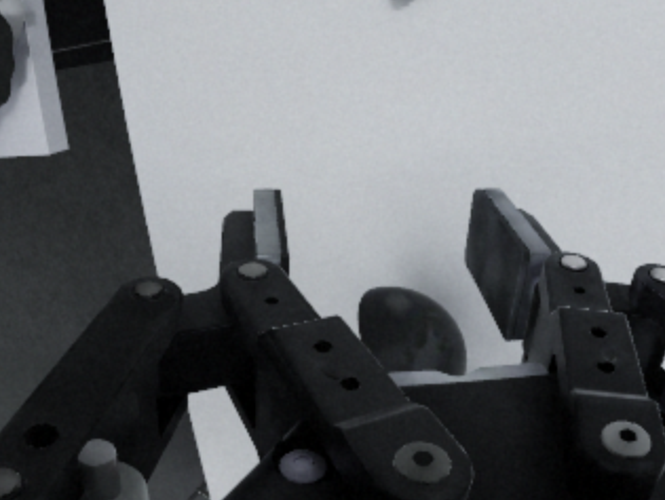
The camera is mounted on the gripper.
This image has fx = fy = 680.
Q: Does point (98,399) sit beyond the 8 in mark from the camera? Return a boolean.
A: False
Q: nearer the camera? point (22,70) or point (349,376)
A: point (349,376)
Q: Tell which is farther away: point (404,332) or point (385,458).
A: point (404,332)
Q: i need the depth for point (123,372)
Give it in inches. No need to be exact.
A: 4
